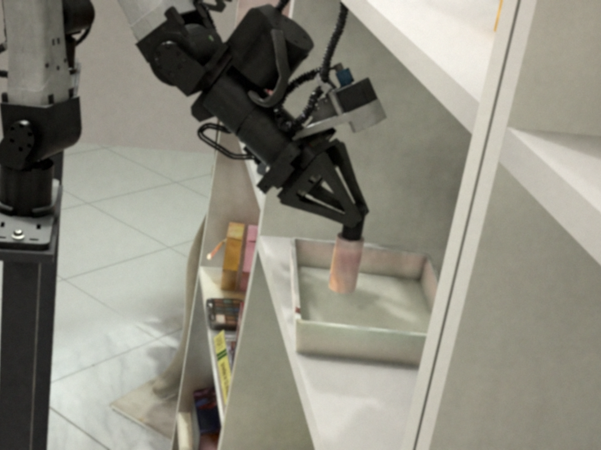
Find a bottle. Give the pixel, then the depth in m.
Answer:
(344, 259), 1.023 m

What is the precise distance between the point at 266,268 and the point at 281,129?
235 millimetres

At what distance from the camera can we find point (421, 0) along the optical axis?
2.798 feet

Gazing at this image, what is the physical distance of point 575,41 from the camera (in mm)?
503

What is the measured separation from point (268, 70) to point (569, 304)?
1.634 ft

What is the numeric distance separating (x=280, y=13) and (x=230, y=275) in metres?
0.913

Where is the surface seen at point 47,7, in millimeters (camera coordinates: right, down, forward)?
(-276, -238, 1076)

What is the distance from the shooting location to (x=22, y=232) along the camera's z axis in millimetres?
1103

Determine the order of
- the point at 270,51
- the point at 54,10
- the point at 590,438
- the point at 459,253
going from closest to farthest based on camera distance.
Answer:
the point at 459,253 → the point at 590,438 → the point at 270,51 → the point at 54,10

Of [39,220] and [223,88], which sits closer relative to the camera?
[223,88]

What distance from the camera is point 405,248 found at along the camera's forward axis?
127.7cm

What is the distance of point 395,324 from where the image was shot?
107.1cm

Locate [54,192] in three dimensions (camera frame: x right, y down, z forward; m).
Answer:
(-0.309, -0.041, 1.241)

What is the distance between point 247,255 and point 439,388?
1279 mm

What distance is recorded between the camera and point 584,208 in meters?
0.428

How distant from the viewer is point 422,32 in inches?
28.39

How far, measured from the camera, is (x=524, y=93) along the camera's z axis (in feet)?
1.673

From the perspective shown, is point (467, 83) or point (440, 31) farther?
point (440, 31)
